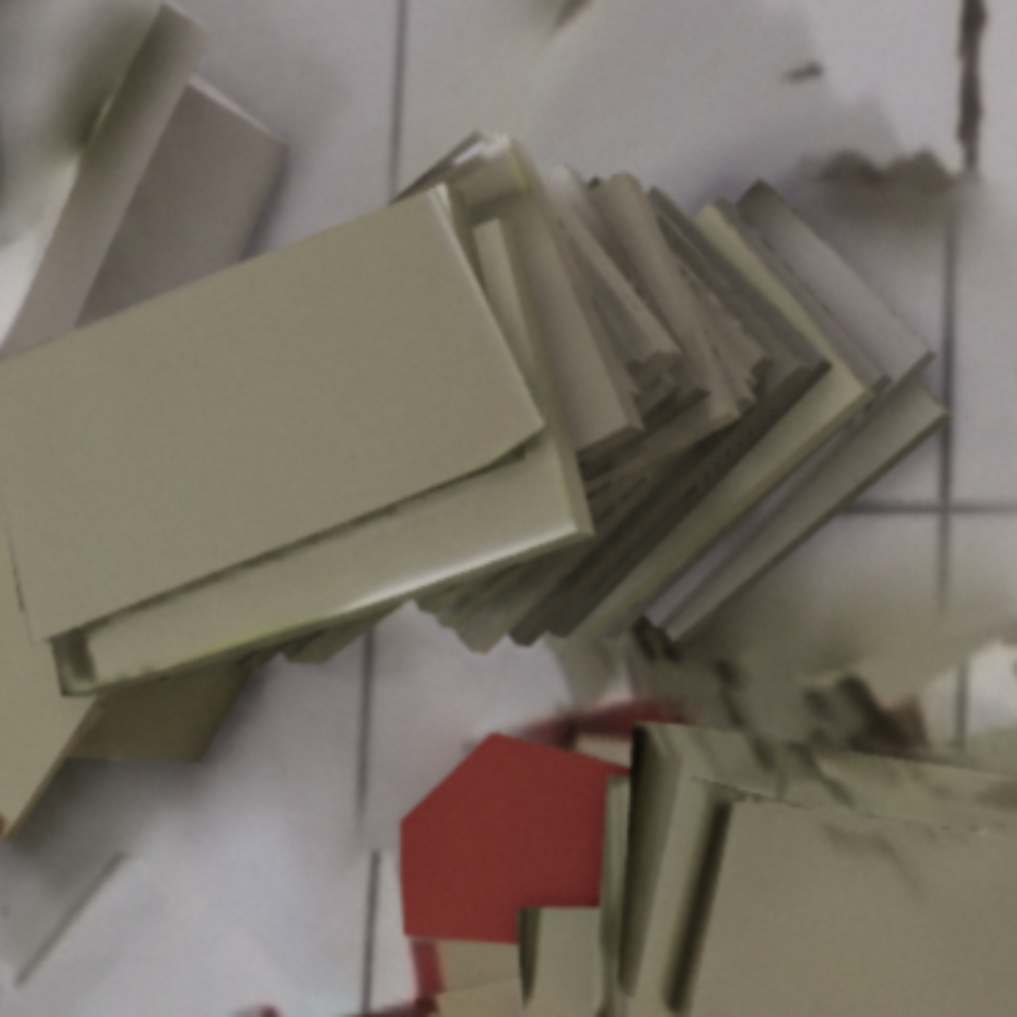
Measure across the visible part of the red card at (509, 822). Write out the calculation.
True size ≈ 10.2 cm
Endpoints: (482, 941), (528, 741)
Size in the image = √((528 − 482)² + (941 − 741)²) = 205 px
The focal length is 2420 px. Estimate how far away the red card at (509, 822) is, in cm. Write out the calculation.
Depth = focal length × true size / size in the image = 2420 × 10.2 / 205 = 120.4 cm
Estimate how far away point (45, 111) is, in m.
1.08
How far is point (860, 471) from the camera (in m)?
1.13
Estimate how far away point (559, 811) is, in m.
1.19
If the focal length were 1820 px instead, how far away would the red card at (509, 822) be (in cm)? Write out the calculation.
Depth = focal length × true size / size in the image = 1820 × 10.2 / 205 = 90.6 cm
